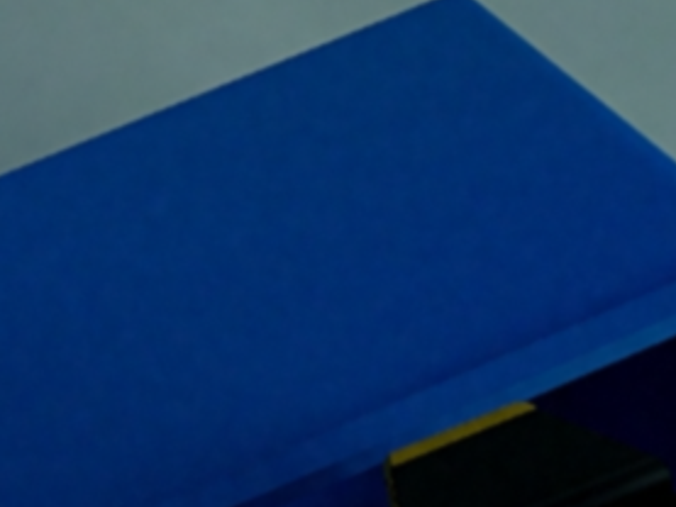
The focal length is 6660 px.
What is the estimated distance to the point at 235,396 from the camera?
1.503 meters

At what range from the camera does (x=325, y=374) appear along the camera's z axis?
1.507 m

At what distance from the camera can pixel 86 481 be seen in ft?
4.866

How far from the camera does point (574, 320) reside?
1.514 meters

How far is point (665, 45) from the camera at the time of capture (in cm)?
183.9

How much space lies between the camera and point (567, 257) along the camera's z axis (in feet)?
5.031

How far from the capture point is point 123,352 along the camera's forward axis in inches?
59.84
